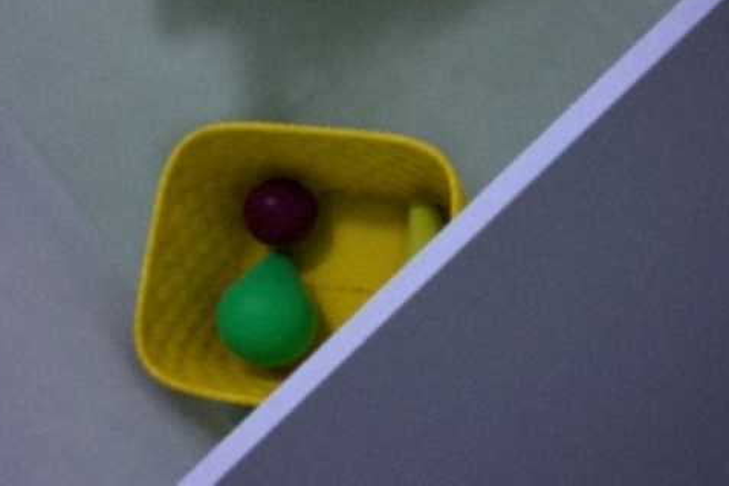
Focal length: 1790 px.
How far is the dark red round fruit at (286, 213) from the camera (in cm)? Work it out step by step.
Actual span ≈ 5.2 cm
Opposite edges: (243, 213), (319, 213)
Apparent span = 319 - 243 = 76 px
Distance from the camera = focal length × actual span / apparent span = 1790 × 5.2 / 76 = 122.5 cm
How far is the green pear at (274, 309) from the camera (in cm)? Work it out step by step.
Actual span ≈ 6.6 cm
Opposite edges: (221, 339), (307, 291)
Apparent span = √((307 - 221)² + (339 - 291)²) = 98 px
Distance from the camera = focal length × actual span / apparent span = 1790 × 6.6 / 98 = 120.6 cm
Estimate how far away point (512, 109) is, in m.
1.21
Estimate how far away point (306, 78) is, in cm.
128.3
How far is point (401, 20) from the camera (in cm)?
125.9
